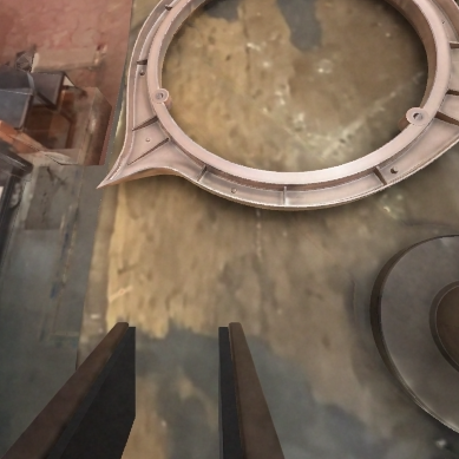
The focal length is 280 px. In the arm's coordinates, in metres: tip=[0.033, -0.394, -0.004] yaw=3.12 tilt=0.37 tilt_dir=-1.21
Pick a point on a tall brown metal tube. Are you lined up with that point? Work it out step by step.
Tall brown metal tube: pixel (431, 303)
Spot straight below the gripper: (215, 333)
Offset right in the image ≈ 0.115 m
Offset up in the image ≈ 0.016 m
Image right, in the arm's axes = (cos(yaw), sin(yaw)) = (cos(3.12), sin(3.12)) = (-1.000, 0.022)
Image up, in the arm's axes = (-sin(yaw), cos(yaw)) = (-0.022, -1.000)
Move = offset right × image right + offset up × image up = 0.115 × (-1.000, 0.022) + 0.016 × (-0.022, -1.000) = (-0.115, -0.013) m
Target = tip + move = (0.033, -0.394) + (-0.115, -0.013) = (-0.082, -0.407) m
Distance to move = √((-0.115)² + (-0.013)²) = 0.116 m
Lined up (within 0.02 m)? 0.116 ≥ 0.02, so no
